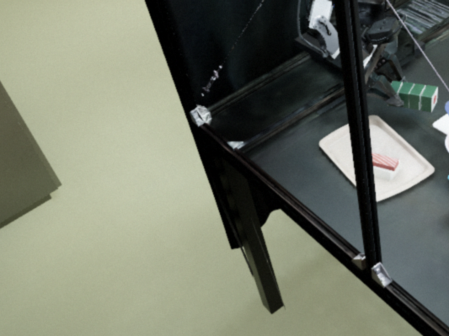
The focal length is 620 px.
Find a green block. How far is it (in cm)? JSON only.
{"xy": [414, 97], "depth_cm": 119.8}
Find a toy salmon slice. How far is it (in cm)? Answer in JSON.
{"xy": [393, 164], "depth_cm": 119.5}
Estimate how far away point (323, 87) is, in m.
1.476
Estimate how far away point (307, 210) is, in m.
1.181
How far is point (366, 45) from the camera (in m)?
1.167
